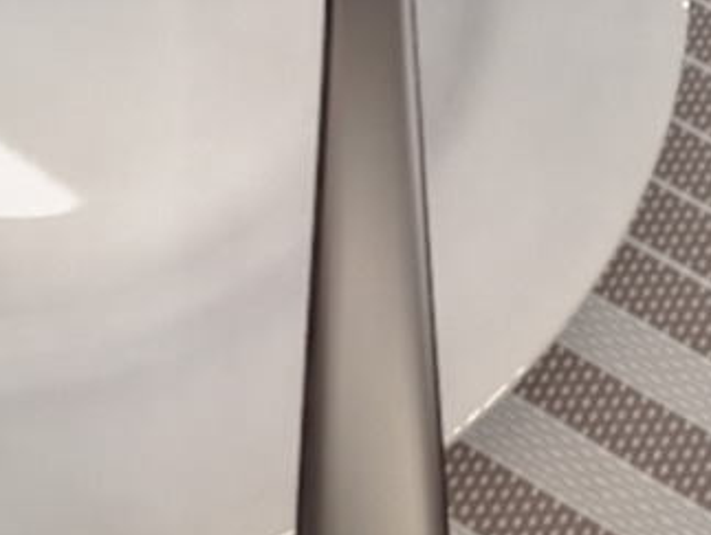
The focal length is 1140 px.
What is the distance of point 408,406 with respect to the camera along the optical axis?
81mm

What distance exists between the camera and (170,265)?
18.4cm

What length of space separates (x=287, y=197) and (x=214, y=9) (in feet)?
0.133

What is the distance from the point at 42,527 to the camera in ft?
0.486

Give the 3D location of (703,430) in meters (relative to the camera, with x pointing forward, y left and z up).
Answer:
(0.186, -0.057, -0.027)

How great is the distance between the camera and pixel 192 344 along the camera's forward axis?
165 millimetres

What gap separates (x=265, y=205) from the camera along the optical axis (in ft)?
0.614

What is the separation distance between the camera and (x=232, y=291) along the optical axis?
175 millimetres

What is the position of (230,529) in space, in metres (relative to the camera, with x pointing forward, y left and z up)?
(0.146, 0.016, -0.033)

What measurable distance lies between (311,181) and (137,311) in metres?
0.035

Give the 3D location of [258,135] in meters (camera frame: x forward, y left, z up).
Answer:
(0.195, 0.016, 0.023)

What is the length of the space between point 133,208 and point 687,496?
4.02 inches

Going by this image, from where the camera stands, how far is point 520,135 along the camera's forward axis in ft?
0.556

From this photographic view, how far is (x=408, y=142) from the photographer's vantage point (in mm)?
88

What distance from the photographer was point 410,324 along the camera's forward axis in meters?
0.083
